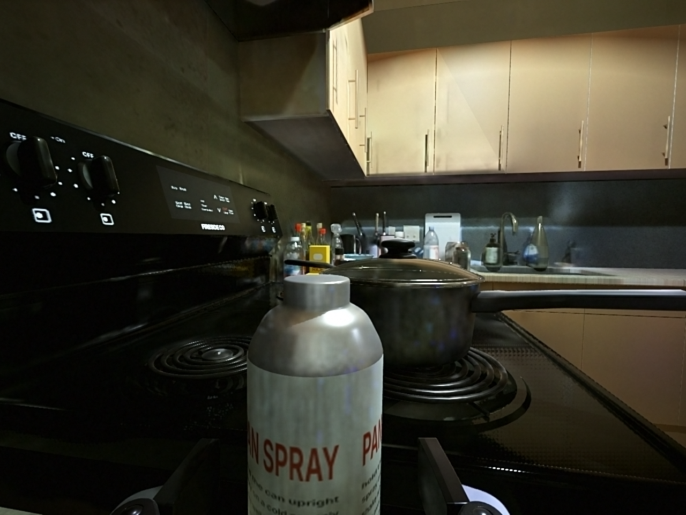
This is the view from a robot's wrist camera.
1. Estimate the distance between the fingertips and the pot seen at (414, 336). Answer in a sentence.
The pot seen at (414, 336) sits 18.6 cm from the gripper's fingertips.
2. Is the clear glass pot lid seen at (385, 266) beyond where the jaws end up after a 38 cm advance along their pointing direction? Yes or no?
no
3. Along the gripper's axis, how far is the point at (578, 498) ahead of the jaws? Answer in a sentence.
Projected onto the approach axis, the distance from the fingertips to the point at (578, 498) comes to 5.0 cm.
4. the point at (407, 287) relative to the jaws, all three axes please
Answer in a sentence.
The move that takes the tool tip to the point at (407, 287), in its own frame, is 7.1 cm right, 6.2 cm up and 15.6 cm forward.
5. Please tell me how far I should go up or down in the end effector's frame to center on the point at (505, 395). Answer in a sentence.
In gripper coordinates, the vertical correction needed to align with the point at (505, 395) is 4.5 cm down.
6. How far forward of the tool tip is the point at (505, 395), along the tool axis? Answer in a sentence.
The remaining forward travel before the fingers are even with the point at (505, 395) is 17.2 cm.
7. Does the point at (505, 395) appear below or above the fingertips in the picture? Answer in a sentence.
In the picture, the point at (505, 395) is above the fingertips.
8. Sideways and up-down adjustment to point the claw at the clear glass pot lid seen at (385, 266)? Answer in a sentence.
To point right at the clear glass pot lid seen at (385, 266), I need to shift 5.5 cm right and 8.2 cm up.
